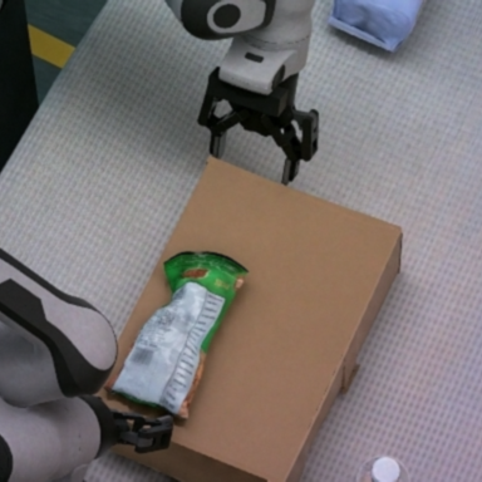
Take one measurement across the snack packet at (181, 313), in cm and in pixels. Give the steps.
Actual size ≈ 20.1 cm
Edges: (145, 404), (207, 251)
Apparent size = √((207 - 145)² + (404 - 251)²) = 165 px
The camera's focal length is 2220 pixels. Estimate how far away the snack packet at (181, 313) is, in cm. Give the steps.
Distance = focal length · actual size / apparent size = 2220 · 20.1 / 165 = 270.4 cm
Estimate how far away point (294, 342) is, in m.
2.607
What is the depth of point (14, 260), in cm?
221.4
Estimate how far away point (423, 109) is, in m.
2.879
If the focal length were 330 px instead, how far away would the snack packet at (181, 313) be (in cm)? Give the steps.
Distance = focal length · actual size / apparent size = 330 · 20.1 / 165 = 40.2 cm
